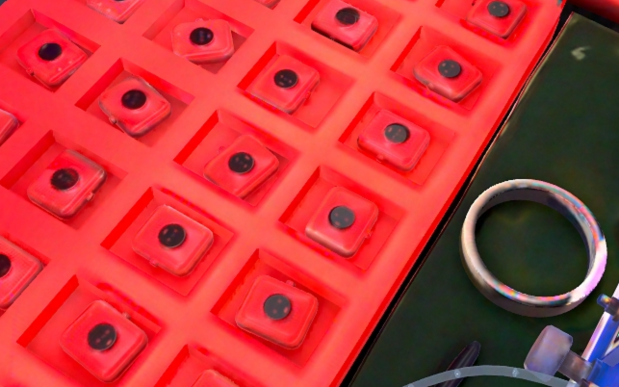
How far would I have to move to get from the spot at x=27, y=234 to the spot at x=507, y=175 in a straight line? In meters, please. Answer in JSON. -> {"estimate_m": 0.293}
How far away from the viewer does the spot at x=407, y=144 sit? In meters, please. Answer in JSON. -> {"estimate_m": 0.523}
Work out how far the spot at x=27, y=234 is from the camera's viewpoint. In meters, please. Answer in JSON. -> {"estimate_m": 0.477}
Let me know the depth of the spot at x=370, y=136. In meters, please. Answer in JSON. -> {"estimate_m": 0.526}
